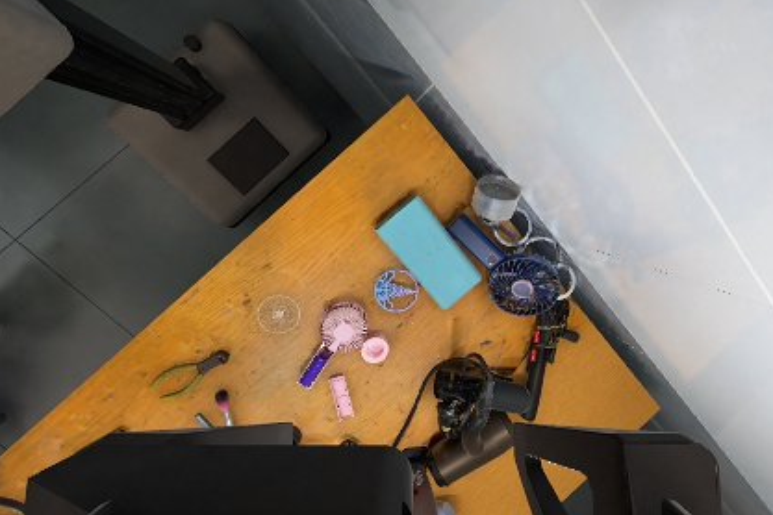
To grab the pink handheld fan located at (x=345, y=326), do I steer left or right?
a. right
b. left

b. left

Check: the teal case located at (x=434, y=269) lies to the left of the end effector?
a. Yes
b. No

b. No

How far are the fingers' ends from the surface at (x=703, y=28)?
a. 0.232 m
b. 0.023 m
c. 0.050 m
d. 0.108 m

a. 0.232 m

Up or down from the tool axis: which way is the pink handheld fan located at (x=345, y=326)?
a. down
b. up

a. down

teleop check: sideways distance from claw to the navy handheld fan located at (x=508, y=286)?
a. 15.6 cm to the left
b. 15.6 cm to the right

b. 15.6 cm to the right

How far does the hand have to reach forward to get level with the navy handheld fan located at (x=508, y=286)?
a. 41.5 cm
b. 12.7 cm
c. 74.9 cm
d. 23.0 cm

a. 41.5 cm

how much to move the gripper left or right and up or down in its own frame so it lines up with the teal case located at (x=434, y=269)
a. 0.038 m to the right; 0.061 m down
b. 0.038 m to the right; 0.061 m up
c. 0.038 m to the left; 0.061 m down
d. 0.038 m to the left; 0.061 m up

b. 0.038 m to the right; 0.061 m up

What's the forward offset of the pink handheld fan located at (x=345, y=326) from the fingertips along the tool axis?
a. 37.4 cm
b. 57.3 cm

a. 37.4 cm

